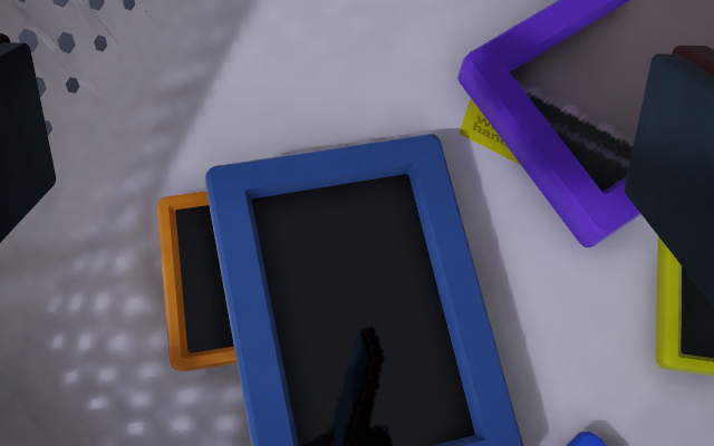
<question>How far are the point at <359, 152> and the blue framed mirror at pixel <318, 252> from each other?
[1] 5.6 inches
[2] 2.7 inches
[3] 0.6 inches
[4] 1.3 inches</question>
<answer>[4] 1.3 inches</answer>
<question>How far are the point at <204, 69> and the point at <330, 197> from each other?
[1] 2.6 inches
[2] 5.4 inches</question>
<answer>[1] 2.6 inches</answer>
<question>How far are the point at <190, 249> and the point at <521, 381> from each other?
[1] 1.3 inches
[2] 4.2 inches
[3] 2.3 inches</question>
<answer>[2] 4.2 inches</answer>
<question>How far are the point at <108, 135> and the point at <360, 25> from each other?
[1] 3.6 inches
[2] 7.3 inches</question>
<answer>[1] 3.6 inches</answer>
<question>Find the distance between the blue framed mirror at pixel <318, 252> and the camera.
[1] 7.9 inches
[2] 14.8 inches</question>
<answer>[1] 7.9 inches</answer>
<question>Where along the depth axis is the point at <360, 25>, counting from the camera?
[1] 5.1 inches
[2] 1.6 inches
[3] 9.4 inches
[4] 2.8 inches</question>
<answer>[3] 9.4 inches</answer>
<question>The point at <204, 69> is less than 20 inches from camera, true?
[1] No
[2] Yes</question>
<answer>[2] Yes</answer>
